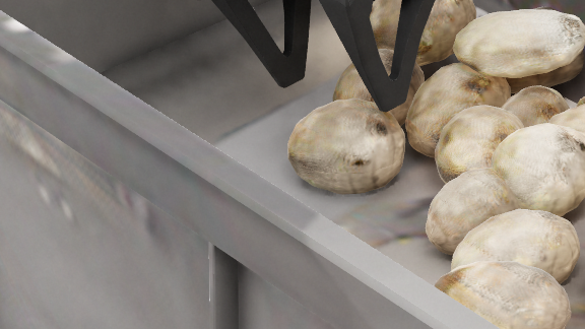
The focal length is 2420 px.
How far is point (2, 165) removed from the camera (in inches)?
35.89

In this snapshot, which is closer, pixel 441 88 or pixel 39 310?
pixel 39 310

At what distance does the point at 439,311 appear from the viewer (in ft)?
2.329

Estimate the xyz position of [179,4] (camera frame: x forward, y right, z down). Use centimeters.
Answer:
(127.7, -6.0, -8.5)

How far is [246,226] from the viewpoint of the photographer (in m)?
0.767

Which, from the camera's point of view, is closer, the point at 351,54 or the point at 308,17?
the point at 351,54

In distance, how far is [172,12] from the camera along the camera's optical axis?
1.276 meters

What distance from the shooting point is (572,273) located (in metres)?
1.098

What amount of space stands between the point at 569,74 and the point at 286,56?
147 millimetres

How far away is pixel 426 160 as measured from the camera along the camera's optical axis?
118.1 centimetres

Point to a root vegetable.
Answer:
[348,165]

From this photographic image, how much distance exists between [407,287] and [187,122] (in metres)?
0.508

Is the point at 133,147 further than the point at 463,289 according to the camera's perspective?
No

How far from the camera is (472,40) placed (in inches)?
45.83

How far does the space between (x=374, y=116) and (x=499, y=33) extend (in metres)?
0.074

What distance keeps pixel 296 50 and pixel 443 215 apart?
4.95 inches

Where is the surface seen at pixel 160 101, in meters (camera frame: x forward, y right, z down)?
(1.235, -0.067, -0.032)

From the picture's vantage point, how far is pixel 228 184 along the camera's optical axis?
30.33 inches
